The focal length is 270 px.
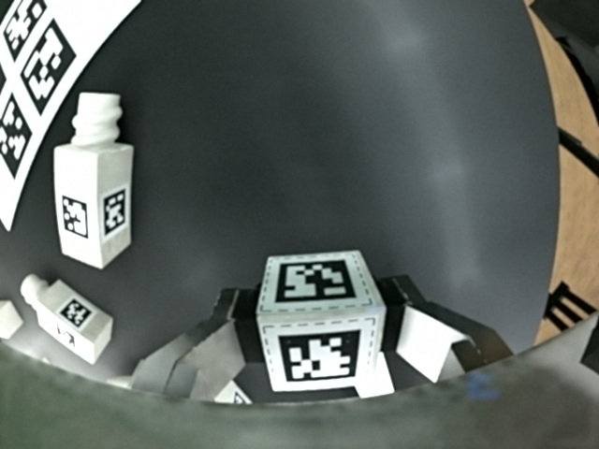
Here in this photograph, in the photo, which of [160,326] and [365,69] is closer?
[365,69]

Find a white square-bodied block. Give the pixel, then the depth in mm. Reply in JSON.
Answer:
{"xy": [91, 226], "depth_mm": 96}

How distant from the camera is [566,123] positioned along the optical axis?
74.6cm

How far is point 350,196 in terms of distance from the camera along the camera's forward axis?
12.5 cm

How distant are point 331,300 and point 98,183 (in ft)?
0.344

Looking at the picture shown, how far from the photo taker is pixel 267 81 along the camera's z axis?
4.13 inches

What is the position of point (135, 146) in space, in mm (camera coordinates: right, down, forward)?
(-83, -40, 113)

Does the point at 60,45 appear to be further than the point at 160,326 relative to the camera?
No

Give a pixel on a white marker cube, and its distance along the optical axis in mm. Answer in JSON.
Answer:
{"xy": [331, 300], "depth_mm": 60}

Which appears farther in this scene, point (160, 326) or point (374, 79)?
point (160, 326)

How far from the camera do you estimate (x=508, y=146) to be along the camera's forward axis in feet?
0.373

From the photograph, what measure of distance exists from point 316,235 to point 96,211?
0.347ft

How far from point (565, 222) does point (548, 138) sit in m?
1.535

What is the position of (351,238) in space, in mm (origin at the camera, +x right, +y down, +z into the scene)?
(26, 7, 133)

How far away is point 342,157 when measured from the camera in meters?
0.118

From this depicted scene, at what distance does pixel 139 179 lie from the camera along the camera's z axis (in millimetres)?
120

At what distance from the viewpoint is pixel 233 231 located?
13.1 cm

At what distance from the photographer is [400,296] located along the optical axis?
67 millimetres
